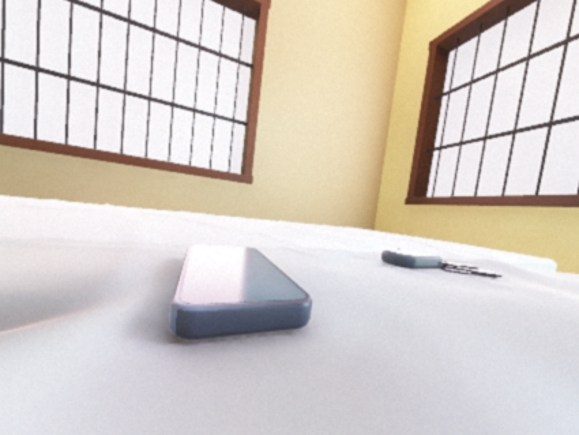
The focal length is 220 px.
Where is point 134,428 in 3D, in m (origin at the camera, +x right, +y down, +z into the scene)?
(-0.030, 0.041, 0.040)

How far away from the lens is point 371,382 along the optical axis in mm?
60

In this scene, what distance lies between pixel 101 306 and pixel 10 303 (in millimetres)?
33

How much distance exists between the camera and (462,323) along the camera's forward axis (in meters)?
0.103

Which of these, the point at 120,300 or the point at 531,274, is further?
the point at 531,274

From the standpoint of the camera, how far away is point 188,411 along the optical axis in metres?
0.045

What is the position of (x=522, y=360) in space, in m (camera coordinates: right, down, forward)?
(0.085, 0.053, 0.078)

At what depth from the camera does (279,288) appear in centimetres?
9.4

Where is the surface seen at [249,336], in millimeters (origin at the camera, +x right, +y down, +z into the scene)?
(-14, 44, 76)

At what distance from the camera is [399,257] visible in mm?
232

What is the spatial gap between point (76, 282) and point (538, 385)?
0.186 metres

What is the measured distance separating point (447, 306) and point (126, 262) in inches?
7.91

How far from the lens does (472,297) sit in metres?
0.146

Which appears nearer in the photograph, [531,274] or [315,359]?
[315,359]

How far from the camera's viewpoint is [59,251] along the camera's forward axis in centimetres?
15.1

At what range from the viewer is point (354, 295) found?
0.126m

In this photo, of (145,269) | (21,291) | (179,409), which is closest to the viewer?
(179,409)

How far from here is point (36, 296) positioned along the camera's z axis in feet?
0.287

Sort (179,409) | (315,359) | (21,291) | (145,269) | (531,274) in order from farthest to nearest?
1. (531,274)
2. (145,269)
3. (21,291)
4. (315,359)
5. (179,409)

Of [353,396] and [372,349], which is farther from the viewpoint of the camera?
[372,349]

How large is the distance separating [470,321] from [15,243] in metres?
0.296
